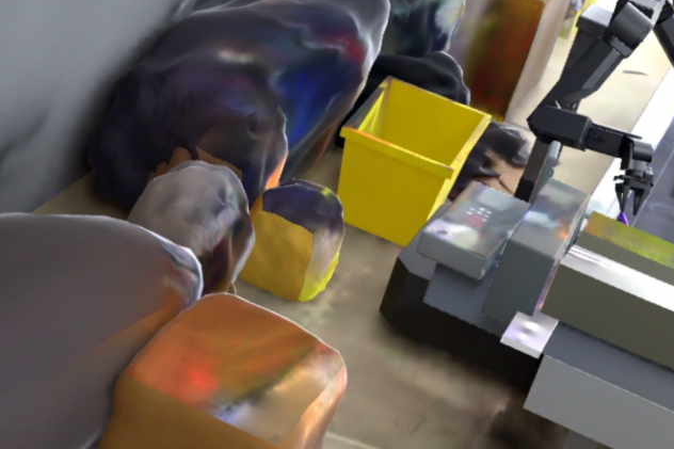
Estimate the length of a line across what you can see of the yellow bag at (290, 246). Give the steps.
True span ≈ 38.9 cm
Edge pixels: (278, 296), (307, 181)
Span in the image = √((307 - 278)² + (296 - 181)²) = 119 px
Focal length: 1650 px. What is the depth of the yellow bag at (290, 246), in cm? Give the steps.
Depth = focal length × true span / span in the image = 1650 × 38.9 / 119 = 539.4 cm
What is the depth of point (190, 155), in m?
5.203
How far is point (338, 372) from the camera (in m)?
4.283
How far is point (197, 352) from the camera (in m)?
4.118
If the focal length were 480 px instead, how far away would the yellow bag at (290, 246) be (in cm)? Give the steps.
Depth = focal length × true span / span in the image = 480 × 38.9 / 119 = 156.9 cm
